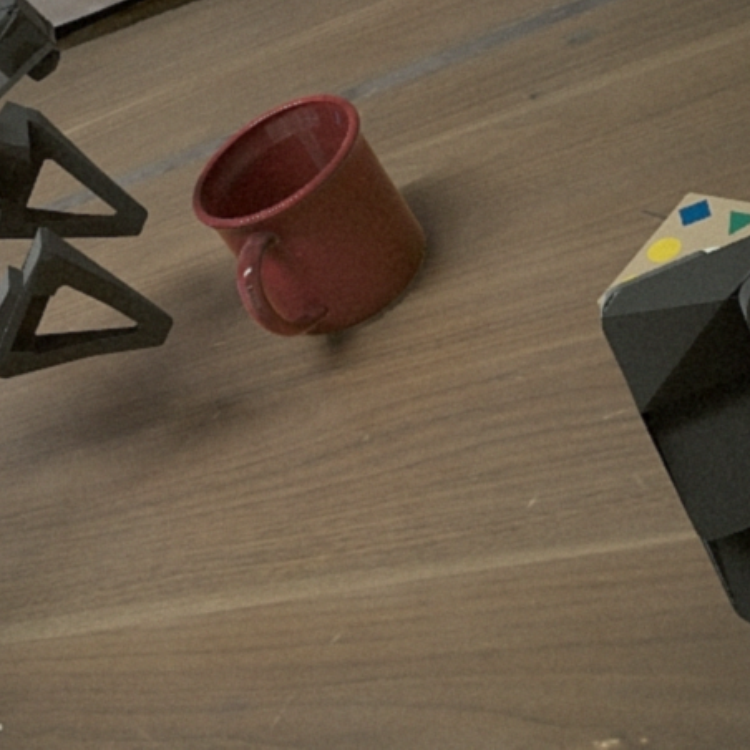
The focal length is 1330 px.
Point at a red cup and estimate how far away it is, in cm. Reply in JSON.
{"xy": [304, 256], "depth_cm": 59.9}
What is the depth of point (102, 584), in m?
0.598
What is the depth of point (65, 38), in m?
1.118
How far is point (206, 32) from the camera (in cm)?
96.6
